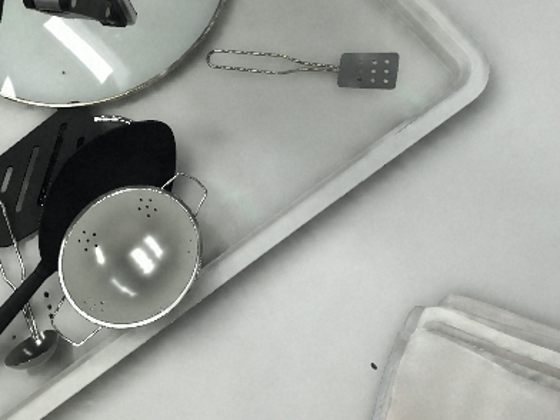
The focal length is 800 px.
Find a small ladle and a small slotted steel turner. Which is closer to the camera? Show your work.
Small ladle: at (40, 346), depth: about 54.3 cm
Small slotted steel turner: at (346, 80), depth: about 60.5 cm
Depths: 54.3 < 60.5
Closer to the camera: small ladle
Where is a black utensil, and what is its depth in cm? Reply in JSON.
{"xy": [66, 195], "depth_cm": 56.7}
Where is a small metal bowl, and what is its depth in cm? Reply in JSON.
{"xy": [159, 262], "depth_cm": 55.5}
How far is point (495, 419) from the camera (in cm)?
46.3
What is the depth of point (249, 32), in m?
0.64
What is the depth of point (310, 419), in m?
0.52
